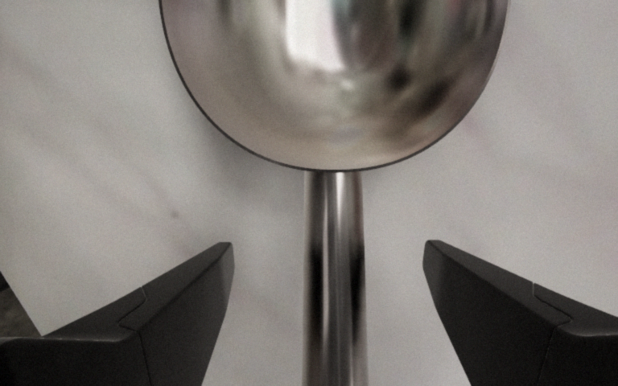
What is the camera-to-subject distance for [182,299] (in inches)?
2.88

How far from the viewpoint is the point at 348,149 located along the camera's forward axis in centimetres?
12.1

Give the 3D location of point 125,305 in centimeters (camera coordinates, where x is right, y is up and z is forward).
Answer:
(-3.6, -2.2, 6.7)

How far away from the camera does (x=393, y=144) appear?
0.374ft

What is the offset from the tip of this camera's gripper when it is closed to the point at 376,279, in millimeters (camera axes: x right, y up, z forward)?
(26, -21, 55)

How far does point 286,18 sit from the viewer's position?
0.139 m

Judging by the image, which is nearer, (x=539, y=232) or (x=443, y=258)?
(x=443, y=258)

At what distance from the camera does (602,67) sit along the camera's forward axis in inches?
6.31

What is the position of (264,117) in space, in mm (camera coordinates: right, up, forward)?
(-17, 28, 129)

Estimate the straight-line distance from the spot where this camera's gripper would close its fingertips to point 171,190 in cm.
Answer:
7.8

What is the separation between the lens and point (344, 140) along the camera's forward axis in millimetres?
128

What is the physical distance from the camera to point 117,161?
14.3 cm

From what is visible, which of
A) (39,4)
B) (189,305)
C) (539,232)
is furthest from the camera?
(539,232)

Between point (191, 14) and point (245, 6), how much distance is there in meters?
0.027

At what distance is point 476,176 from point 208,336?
0.136 m

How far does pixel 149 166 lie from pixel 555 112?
7.32 inches

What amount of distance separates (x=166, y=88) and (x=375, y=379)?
17.0 centimetres

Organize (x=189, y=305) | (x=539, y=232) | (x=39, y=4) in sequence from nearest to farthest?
(x=189, y=305), (x=39, y=4), (x=539, y=232)

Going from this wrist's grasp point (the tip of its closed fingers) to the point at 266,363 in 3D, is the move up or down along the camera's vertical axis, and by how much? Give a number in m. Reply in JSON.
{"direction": "down", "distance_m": 0.062}

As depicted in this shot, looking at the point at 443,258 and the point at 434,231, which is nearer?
the point at 443,258

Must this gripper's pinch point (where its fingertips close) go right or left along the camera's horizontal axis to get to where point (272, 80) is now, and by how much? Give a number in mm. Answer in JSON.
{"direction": "left", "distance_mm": 21}

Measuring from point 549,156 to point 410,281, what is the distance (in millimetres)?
89

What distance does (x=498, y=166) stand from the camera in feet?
0.535

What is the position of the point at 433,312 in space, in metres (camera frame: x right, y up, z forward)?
(0.063, -0.060, 0.173)

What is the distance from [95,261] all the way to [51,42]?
90mm

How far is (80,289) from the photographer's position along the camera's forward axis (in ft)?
0.506

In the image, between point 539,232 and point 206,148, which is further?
point 539,232
